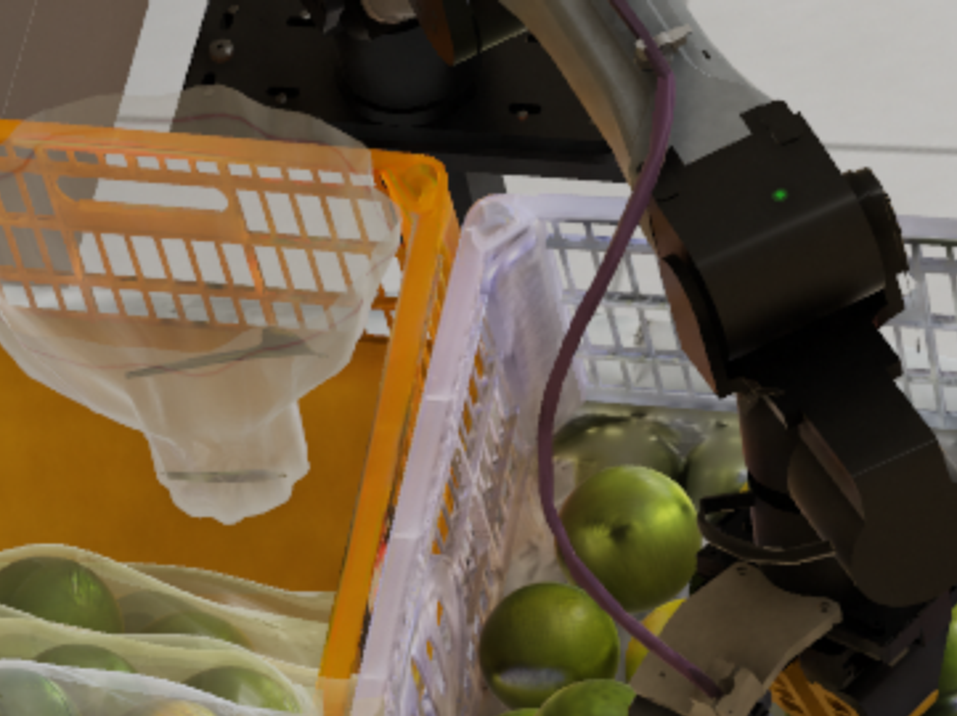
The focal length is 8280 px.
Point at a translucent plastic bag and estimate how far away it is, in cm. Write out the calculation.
Location: (258, 263)
Opposite edges: (90, 410), (222, 85)
Span in pixels = √((222 - 90)² + (410 - 85)²) = 351 px
Real span ≈ 15.0 cm
Depth = focal length · real span / span in pixels = 8280 · 15.0 / 351 = 353.8 cm
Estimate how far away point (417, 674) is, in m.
3.471
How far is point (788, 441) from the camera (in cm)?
314.2
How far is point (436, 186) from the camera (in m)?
3.453
